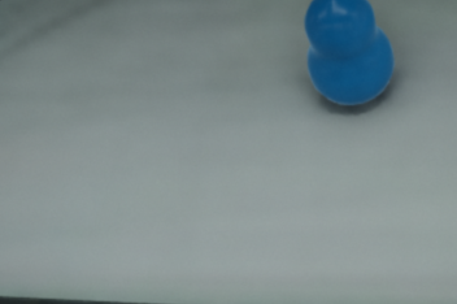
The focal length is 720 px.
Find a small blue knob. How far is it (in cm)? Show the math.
Location: (347, 35)
Opposite edges: (307, 65), (381, 28)
Apparent size = sqrt((381 - 307)**2 + (65 - 28)**2) = 83 px
Actual size ~ 2.3 cm
Distance from the camera = focal length * actual size / apparent size = 720 * 2.3 / 83 = 20.0 cm
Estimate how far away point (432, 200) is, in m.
0.181
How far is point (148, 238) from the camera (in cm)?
19.5
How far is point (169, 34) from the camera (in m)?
0.246
